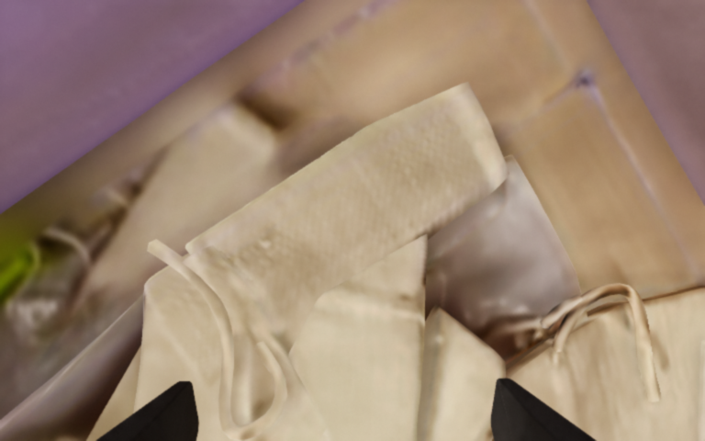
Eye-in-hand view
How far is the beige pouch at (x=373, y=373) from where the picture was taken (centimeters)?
Around 11.4 cm.

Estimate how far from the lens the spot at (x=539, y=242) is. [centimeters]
Around 13.2 cm.

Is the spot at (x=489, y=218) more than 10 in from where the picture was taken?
No.

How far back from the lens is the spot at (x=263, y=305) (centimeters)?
Around 11.3 cm.

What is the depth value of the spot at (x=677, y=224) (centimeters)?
Around 14.4 cm.

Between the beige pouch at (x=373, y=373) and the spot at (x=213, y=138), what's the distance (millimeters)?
Around 82 mm.

